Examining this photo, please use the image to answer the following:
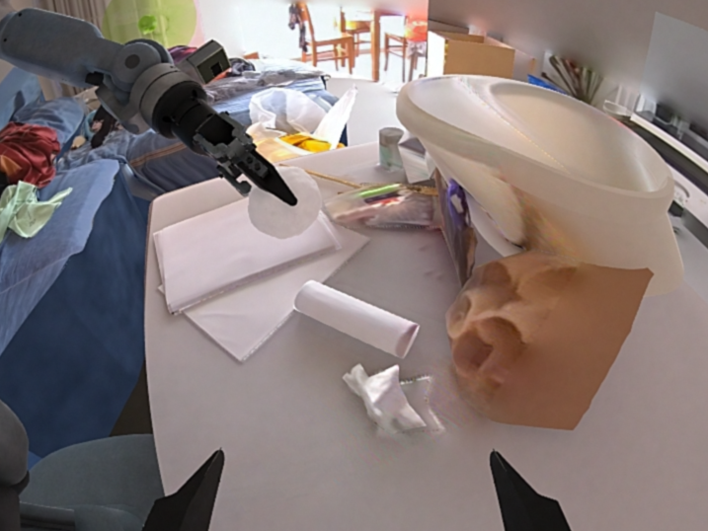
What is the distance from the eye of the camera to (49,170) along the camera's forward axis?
876 millimetres

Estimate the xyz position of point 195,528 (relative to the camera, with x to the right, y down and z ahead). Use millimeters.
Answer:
(-51, 83, 79)

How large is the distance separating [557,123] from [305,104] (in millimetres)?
782

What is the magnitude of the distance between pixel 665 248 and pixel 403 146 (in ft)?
1.374

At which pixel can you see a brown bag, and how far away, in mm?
[554,366], 274 mm

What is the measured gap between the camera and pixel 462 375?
0.316 m

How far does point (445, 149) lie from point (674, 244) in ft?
1.067

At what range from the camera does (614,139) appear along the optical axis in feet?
1.285

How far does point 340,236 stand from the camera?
0.484 meters

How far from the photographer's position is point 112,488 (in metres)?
0.363

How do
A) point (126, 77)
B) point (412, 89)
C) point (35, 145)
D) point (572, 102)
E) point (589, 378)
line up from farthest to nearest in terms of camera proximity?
point (35, 145)
point (572, 102)
point (412, 89)
point (126, 77)
point (589, 378)

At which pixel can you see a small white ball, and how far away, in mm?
[305, 190], 286 mm

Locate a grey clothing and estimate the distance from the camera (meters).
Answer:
[232, 89], 1.195 meters

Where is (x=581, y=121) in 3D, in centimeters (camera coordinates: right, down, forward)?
(37.1, -23.7, 44.6)

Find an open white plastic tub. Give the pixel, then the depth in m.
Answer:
[546, 155], 0.539 m

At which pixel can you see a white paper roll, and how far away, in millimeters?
[395,333], 332 millimeters

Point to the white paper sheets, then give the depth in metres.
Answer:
(197, 250), 0.462 metres

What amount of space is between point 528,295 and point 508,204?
0.308 ft

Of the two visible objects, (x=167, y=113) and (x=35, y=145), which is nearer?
(x=167, y=113)

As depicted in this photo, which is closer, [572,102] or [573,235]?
[573,235]

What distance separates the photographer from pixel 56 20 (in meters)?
0.228

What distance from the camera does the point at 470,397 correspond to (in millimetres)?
301

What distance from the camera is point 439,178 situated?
481 millimetres
